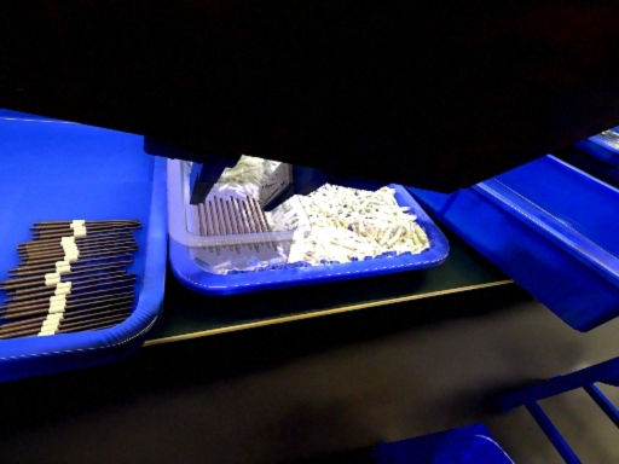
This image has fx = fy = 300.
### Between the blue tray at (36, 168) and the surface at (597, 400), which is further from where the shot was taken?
surface at (597, 400)

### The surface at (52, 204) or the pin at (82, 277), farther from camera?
surface at (52, 204)

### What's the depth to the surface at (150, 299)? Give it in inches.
8.6

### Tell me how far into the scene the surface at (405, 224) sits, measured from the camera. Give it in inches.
15.4

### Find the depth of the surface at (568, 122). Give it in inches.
3.4

